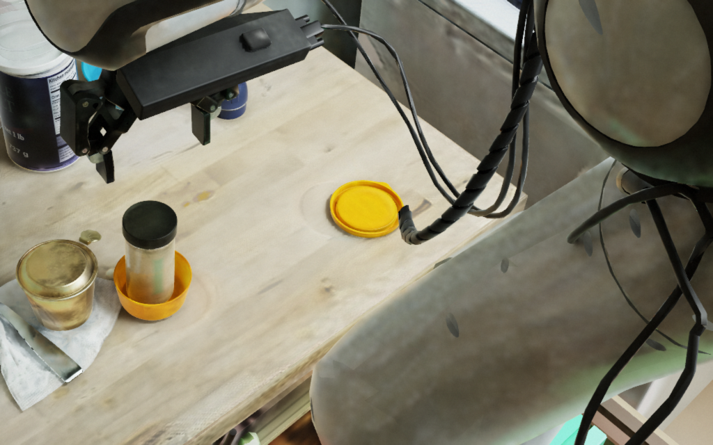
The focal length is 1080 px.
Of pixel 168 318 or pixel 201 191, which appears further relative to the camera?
pixel 201 191

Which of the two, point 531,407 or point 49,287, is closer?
point 531,407

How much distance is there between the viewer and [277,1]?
161.7 cm

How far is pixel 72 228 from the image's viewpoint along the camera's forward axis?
44.05 inches

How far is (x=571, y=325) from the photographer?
0.513 metres

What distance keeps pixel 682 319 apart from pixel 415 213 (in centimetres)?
72.7

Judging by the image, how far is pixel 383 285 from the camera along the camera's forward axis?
43.71 inches

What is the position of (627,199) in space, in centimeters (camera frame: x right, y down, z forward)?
(10.6, -0.9, 42.4)

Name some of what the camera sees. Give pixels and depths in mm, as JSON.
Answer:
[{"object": "silver metal utensil", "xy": [49, 355], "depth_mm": 1000}, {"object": "gold metallic cup", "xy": [52, 283], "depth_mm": 979}, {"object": "yellow lid", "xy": [377, 211], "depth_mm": 1170}]

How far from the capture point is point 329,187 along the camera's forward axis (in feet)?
3.926

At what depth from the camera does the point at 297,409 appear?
56.41 inches

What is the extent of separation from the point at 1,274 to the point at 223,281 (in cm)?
21.8

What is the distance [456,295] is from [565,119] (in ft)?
2.895

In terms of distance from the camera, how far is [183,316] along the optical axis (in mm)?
1058

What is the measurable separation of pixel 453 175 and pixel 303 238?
201 mm

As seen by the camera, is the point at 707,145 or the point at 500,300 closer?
the point at 707,145

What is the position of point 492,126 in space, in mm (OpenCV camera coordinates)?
(191, -135, 1522)

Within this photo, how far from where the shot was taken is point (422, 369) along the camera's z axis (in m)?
0.576
